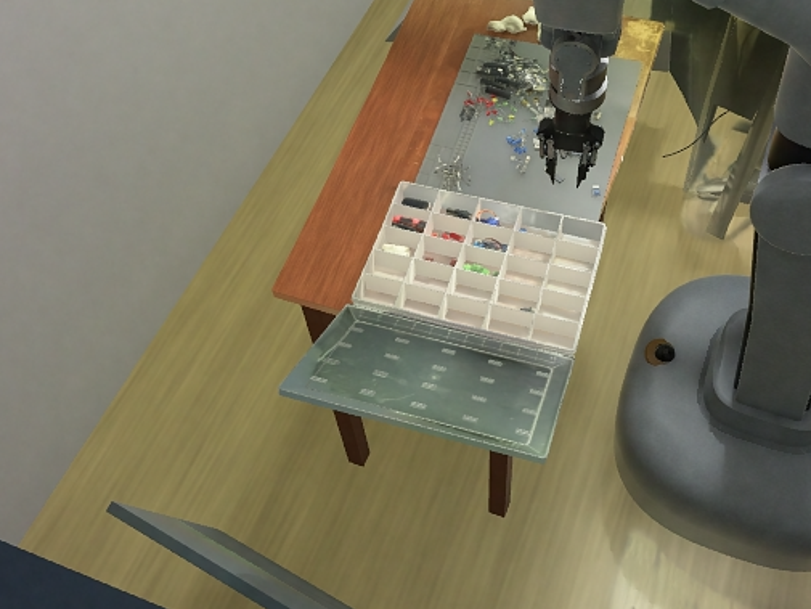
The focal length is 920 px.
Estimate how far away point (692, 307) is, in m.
1.888
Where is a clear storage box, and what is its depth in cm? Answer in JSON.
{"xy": [374, 367], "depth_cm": 118.6}
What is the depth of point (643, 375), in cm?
181.2
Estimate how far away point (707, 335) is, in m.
1.846
